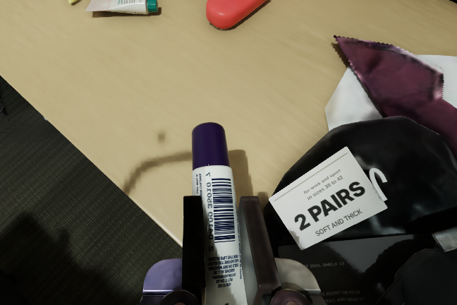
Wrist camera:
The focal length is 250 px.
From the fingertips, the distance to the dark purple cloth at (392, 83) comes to 7.4 inches.
